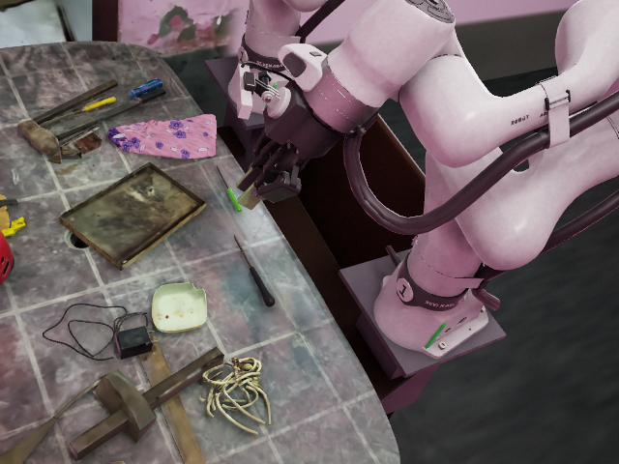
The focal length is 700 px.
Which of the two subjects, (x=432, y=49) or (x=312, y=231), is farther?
(x=312, y=231)

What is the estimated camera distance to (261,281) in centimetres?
127.0

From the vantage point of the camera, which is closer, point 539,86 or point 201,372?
point 539,86

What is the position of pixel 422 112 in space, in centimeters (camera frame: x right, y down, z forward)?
(12.9, -13.7, 80.5)

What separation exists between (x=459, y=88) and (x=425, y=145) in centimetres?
7.5

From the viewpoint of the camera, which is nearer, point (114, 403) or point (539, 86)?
point (539, 86)

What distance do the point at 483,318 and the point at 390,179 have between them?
37.2cm

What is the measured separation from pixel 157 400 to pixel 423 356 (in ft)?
1.55

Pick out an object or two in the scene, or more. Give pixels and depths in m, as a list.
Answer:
- shallow metal tray [113,217]: 1.308 m
- pink patterned cloth [167,141]: 1.452 m
- flat wooden slat [189,443]: 1.054 m
- shallow cream tray [171,304]: 1.210 m
- black charger [137,341]: 1.114 m

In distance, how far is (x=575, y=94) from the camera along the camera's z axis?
819 mm

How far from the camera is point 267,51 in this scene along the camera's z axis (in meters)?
1.49

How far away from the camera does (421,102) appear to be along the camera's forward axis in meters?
0.81

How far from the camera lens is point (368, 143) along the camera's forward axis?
5.140ft

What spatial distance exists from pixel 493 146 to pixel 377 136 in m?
0.73

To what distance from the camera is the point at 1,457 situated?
0.98 meters

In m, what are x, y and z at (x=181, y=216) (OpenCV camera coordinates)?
(-0.245, -0.031, 1.347)

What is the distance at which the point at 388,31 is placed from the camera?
76.1 centimetres

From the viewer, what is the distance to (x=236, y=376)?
1115 mm
